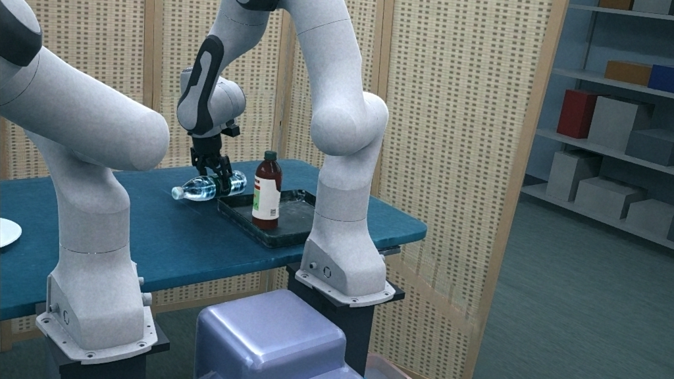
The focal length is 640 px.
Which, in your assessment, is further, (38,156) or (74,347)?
(38,156)

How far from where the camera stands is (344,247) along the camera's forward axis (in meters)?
1.292

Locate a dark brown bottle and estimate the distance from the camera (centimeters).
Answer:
(262, 199), 156.6 centimeters

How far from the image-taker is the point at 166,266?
1343 mm

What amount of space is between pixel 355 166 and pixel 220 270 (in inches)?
14.45

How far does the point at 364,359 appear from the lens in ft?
4.713

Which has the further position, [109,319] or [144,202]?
[144,202]

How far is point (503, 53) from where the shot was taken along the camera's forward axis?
1.857m

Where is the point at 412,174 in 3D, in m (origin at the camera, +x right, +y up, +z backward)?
(0.248, 0.049, -2.110)

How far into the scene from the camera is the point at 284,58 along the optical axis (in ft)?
7.979

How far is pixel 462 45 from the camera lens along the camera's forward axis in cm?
192.3

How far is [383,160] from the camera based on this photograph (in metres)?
2.162

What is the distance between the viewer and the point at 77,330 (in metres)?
0.999

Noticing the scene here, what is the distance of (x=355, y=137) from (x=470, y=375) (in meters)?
1.258

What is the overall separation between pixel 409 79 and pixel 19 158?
126.8 centimetres

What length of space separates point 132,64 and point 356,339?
128.9cm

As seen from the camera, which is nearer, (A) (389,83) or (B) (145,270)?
(B) (145,270)

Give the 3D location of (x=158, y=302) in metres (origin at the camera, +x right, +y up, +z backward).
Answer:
(-0.693, -0.439, -2.500)
